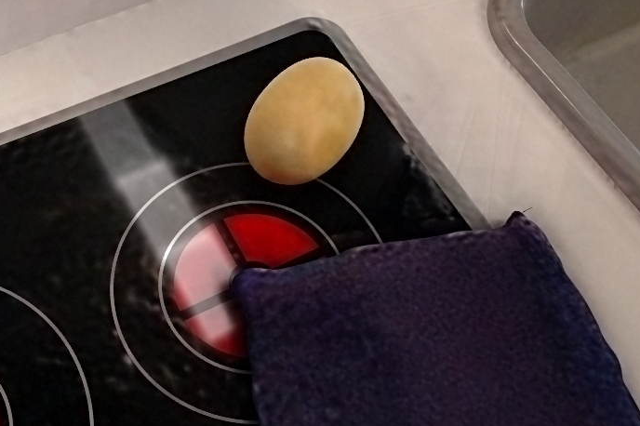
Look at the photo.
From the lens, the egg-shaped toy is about 21 cm away.
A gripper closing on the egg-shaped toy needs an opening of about 4 cm.
